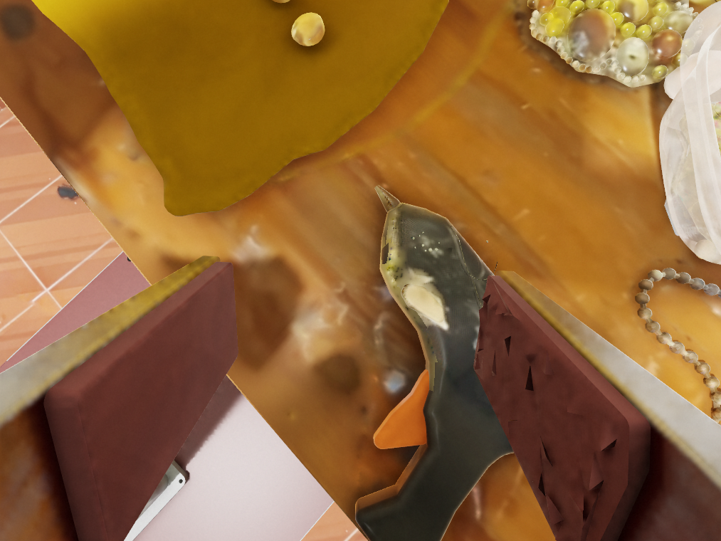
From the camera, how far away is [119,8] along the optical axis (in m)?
0.170

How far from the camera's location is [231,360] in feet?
0.251

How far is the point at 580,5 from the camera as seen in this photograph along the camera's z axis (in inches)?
7.28

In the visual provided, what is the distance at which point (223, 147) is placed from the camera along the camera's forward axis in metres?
0.170

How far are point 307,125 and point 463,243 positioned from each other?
8.6 cm

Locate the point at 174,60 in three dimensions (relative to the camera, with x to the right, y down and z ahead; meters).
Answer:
(-0.088, -0.100, 0.178)

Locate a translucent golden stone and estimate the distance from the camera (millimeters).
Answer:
(309, 25), 178 millimeters

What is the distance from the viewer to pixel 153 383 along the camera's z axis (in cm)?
4.7

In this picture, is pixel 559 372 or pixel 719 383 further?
pixel 719 383

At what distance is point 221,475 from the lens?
2.057 feet

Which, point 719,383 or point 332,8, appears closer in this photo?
point 719,383

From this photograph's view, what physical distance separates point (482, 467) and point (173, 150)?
185 mm

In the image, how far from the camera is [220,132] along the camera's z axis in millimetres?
173

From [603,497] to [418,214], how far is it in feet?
0.422

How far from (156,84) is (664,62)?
0.816 feet

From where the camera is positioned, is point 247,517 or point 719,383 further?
point 247,517

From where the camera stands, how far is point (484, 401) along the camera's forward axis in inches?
5.71

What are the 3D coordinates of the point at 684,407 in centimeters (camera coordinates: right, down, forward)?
(3.1, 1.3, 3.6)
